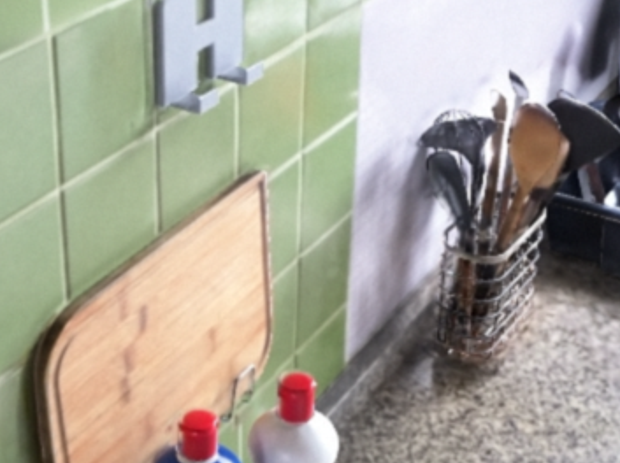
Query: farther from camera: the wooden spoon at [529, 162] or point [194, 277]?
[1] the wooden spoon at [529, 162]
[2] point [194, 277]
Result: 1
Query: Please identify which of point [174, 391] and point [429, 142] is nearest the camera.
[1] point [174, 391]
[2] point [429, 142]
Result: 1
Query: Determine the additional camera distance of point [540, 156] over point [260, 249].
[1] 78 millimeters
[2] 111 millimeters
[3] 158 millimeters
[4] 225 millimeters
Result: 4
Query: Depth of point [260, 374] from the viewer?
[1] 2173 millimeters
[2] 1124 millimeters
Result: 2
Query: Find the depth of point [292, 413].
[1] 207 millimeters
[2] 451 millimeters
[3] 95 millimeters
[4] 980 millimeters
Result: 4
